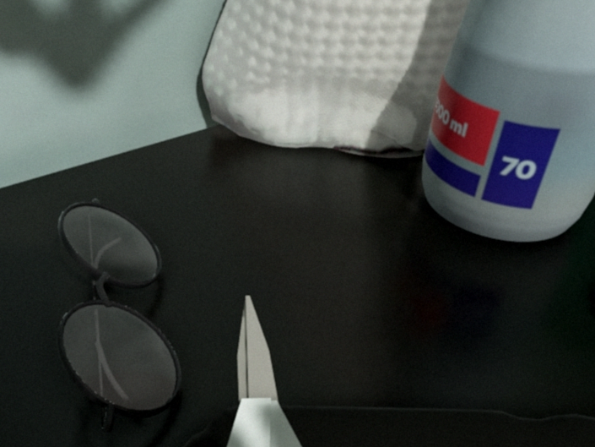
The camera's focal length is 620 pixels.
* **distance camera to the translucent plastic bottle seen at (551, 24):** 10 inches
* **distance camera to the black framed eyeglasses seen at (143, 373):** 9 inches
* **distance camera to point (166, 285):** 11 inches
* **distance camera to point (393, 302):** 11 inches
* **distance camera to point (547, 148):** 11 inches
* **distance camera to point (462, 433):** 8 inches
